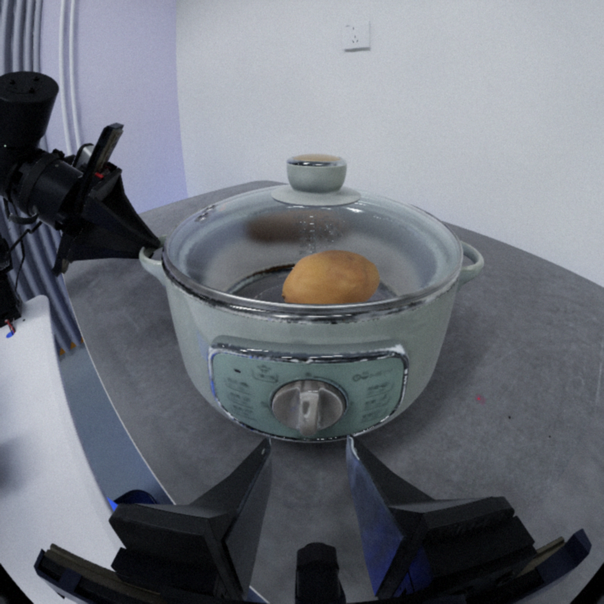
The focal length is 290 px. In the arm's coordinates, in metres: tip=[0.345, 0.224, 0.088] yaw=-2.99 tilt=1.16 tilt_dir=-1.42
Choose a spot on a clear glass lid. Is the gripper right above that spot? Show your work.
Clear glass lid: pixel (375, 246)
Where the gripper would land: (306, 498)
Gap right in the image ≈ 0.038 m
Gap up in the image ≈ 0.083 m
Image right, in the arm's axes = (cos(yaw), sin(yaw)) = (cos(-2.99), sin(-2.99)) = (-0.989, -0.151)
Image up, in the arm's axes = (-sin(yaw), cos(yaw)) = (0.151, -0.989)
Move = gap right * image right + gap up * image up = 0.038 * (-0.989, -0.151) + 0.083 * (0.151, -0.989) = (-0.025, -0.088) m
Target = tip + move = (0.345, 0.224) + (-0.025, -0.088) = (0.320, 0.136) m
Length of the move = sqrt((-0.025)^2 + (-0.088)^2) = 0.091 m
Lined up (within 0.02 m)? 0.091 >= 0.02, so no
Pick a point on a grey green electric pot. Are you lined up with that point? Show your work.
Grey green electric pot: pixel (341, 375)
Where the gripper would land: (306, 498)
Gap right in the image ≈ 0.017 m
Gap up in the image ≈ 0.029 m
Image right, in the arm's axes = (cos(yaw), sin(yaw)) = (cos(-2.99), sin(-2.99)) = (-0.989, -0.151)
Image up, in the arm's axes = (-sin(yaw), cos(yaw)) = (0.151, -0.989)
Move = gap right * image right + gap up * image up = 0.017 * (-0.989, -0.151) + 0.029 * (0.151, -0.989) = (-0.012, -0.031) m
Target = tip + move = (0.345, 0.224) + (-0.012, -0.031) = (0.333, 0.193) m
Length of the move = sqrt((-0.012)^2 + (-0.031)^2) = 0.033 m
Lined up (within 0.02 m)? 0.033 >= 0.02, so no
